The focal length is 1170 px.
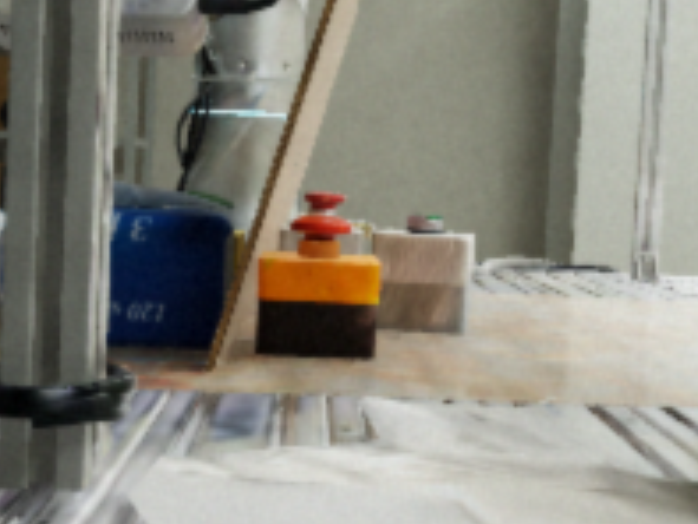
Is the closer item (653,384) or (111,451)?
(111,451)

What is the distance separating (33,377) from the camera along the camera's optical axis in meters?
0.417

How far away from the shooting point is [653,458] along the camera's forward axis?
51.4 cm

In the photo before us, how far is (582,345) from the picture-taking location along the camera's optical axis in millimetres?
845

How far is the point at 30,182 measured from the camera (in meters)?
0.403

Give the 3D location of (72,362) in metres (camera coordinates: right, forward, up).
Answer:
(-0.095, 0.409, -0.035)

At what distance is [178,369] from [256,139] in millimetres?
635

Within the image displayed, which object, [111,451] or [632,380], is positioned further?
[632,380]

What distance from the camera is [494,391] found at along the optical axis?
63.9 cm

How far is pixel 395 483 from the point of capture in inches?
15.43

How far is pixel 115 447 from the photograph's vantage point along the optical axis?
0.477 meters

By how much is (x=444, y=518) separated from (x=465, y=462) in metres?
0.070

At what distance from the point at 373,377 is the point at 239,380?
3.13 inches

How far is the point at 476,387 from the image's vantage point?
0.648 meters

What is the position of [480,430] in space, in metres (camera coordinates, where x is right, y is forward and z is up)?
(0.054, 0.476, -0.069)

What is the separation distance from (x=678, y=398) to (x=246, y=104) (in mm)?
728
